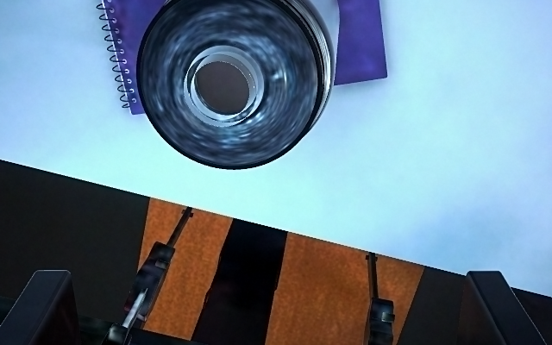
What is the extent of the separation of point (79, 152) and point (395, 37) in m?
0.28

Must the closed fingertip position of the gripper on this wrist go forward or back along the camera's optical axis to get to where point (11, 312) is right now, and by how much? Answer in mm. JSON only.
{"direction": "back", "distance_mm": 33}

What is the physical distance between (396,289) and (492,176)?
2.969 ft

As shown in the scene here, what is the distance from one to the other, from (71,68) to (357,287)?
992mm

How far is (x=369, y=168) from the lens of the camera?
0.50 meters

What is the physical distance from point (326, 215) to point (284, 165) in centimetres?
5.6

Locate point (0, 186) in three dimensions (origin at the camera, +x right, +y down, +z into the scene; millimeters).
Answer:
(-612, 32, 1369)

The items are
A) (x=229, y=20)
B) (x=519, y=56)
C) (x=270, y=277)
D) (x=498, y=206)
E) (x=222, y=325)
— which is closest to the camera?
(x=229, y=20)

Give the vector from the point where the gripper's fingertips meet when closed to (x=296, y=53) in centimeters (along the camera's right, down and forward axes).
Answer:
(0.9, -7.3, 9.0)

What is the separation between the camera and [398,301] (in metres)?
1.36

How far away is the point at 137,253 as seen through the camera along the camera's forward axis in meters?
1.39

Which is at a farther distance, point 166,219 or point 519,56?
point 166,219

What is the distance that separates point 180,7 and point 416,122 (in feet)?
0.93

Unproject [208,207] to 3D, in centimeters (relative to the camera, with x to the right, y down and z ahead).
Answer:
(-5.8, 3.0, 52.8)

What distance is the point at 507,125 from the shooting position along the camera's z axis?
1.562ft

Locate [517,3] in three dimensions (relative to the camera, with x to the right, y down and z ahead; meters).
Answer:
(0.174, -0.122, 0.444)

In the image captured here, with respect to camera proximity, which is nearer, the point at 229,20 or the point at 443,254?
the point at 229,20

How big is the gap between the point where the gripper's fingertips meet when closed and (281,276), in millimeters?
1240

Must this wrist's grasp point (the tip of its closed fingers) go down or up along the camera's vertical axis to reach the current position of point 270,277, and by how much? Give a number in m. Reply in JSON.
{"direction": "down", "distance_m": 0.101}

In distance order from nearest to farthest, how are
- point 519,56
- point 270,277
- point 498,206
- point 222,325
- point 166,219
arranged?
point 519,56
point 498,206
point 222,325
point 270,277
point 166,219

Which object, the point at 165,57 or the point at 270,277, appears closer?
the point at 165,57

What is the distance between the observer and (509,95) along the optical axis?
46.8 centimetres

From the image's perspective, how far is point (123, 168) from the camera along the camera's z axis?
524 mm

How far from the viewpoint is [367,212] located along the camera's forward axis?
1.687 feet

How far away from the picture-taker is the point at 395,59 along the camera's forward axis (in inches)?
18.41

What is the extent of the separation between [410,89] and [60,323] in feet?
1.28

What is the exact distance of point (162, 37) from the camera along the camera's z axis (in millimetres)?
245
